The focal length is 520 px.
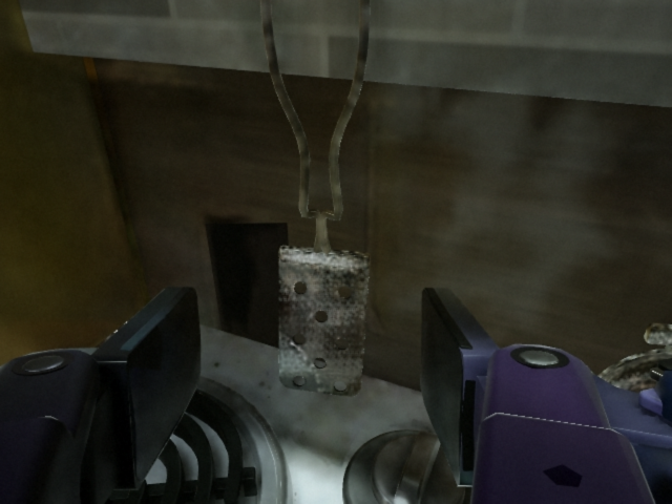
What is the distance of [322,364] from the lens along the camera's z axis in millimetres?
260

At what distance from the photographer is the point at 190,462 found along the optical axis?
0.205 m

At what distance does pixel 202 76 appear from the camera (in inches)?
8.30

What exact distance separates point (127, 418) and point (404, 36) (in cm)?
12.2

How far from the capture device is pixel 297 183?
0.216m

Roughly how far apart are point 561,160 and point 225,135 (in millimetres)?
132

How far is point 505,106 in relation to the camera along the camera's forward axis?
168 millimetres

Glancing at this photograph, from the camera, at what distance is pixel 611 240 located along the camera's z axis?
0.174m

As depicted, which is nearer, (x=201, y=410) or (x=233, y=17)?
(x=233, y=17)

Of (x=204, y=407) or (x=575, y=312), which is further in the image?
(x=204, y=407)

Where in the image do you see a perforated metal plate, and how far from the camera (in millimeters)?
(342, 265), 153 millimeters

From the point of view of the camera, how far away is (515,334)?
207 mm

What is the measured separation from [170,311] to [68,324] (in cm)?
19.4

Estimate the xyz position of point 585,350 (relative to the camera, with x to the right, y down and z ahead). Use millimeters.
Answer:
(95, 37, 198)

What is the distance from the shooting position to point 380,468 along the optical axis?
195 millimetres

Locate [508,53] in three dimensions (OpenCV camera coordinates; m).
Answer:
(0.046, -0.053, 0.138)

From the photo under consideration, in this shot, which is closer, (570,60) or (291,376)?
(570,60)

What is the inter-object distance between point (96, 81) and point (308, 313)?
15.9cm
